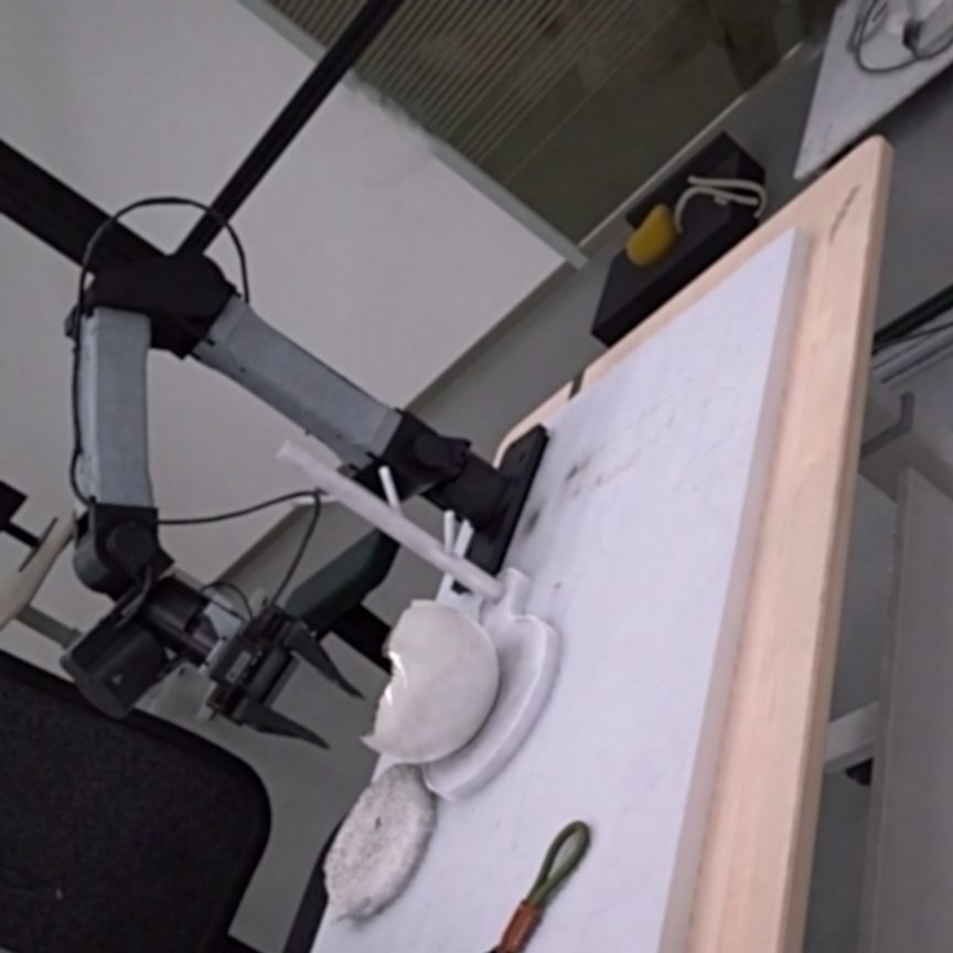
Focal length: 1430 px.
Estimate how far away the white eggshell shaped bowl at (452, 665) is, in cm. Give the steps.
Real size ≈ 13.1 cm
Edges: (416, 763), (457, 609)
Size in pixels = √((457 − 416)² + (763 − 609)²) = 159 px
Distance = focal length × real size ÷ size in pixels = 1430 × 13.1 ÷ 159 = 117.8 cm
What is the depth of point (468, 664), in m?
1.15
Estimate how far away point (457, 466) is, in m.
1.40
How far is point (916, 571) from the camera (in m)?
1.29
